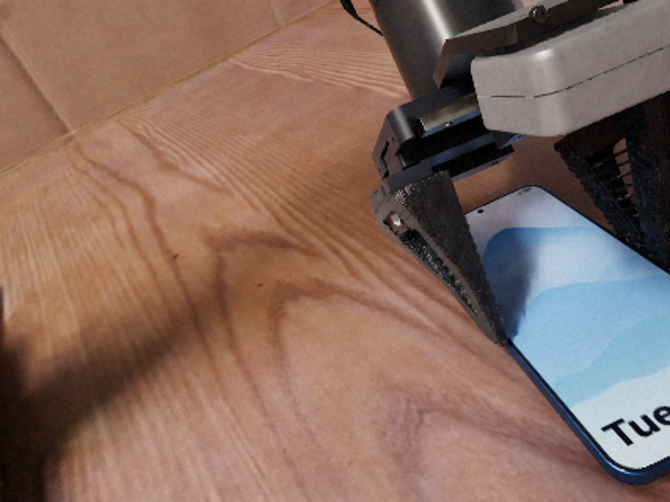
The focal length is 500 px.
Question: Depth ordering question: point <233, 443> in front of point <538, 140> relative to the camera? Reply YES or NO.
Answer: YES

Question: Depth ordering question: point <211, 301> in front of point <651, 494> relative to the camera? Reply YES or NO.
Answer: NO

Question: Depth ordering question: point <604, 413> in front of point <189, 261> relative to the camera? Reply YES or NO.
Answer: YES

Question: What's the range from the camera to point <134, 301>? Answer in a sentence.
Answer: In this image, the depth of point <134, 301> is roughly 33.9 centimetres.

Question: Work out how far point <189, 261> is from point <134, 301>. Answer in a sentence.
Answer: Measured in 3D, the distance from point <189, 261> to point <134, 301> is 4.6 centimetres.

